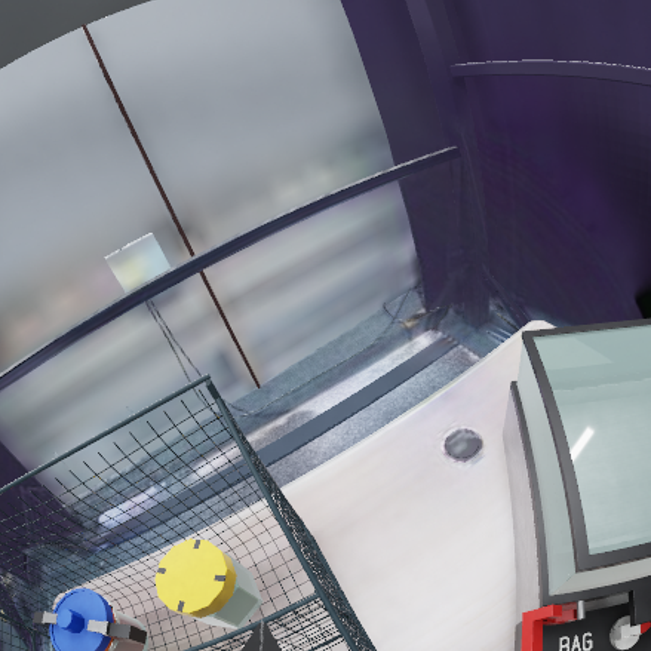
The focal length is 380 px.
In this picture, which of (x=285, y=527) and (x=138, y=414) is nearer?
(x=285, y=527)

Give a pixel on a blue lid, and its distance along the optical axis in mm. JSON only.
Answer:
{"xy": [63, 639], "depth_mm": 178}

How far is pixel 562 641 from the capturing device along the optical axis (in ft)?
0.587

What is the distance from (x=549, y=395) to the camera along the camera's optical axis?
0.238 m

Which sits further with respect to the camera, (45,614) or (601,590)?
(45,614)

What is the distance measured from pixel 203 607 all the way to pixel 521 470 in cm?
27.8

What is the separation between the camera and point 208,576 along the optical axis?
0.722ft

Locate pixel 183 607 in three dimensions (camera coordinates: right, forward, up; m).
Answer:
(-0.094, 0.201, -0.198)

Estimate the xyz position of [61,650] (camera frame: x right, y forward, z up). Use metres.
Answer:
(-0.204, 0.169, -0.264)

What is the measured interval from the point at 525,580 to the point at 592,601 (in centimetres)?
6.5

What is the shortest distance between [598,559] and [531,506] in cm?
10.4

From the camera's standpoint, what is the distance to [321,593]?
15.4 centimetres

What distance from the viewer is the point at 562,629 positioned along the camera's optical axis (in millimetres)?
187

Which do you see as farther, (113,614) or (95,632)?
(113,614)

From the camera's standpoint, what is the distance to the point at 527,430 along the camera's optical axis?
11.31 inches

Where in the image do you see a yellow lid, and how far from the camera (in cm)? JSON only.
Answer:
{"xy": [193, 574], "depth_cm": 22.2}

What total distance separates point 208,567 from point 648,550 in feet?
0.954

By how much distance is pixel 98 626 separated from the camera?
0.609 ft

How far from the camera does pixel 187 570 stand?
22.6cm
